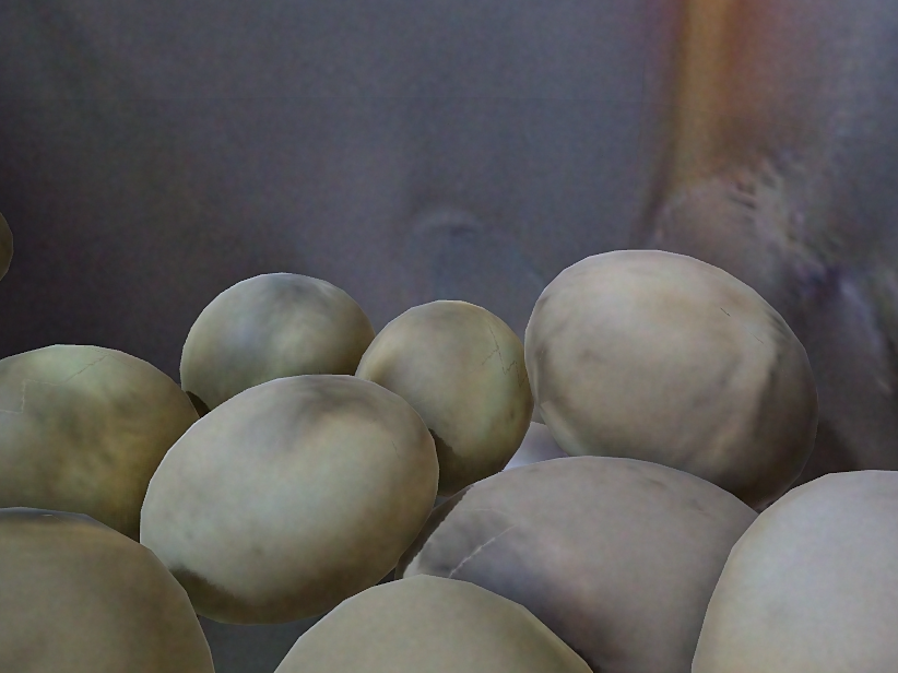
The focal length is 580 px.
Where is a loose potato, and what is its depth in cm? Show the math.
Location: (731, 374)
Opposite edges: (527, 326), (819, 411)
Size in the image = √((819 − 527)² + (411 − 326)²) = 304 px
True size ≈ 4.2 cm
Distance from the camera = focal length × true size / size in the image = 580 × 4.2 / 304 = 8.0 cm
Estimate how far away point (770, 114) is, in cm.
10.0
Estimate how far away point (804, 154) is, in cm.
9.5
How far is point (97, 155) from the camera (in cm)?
14.5
